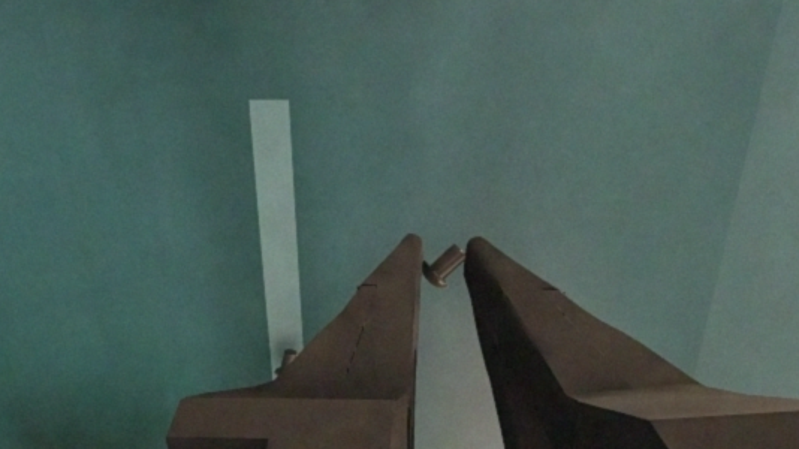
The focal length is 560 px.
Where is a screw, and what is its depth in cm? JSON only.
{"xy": [445, 262], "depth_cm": 13.0}
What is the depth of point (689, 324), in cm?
19.6
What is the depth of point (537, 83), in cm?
16.5
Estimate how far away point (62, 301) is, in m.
0.192
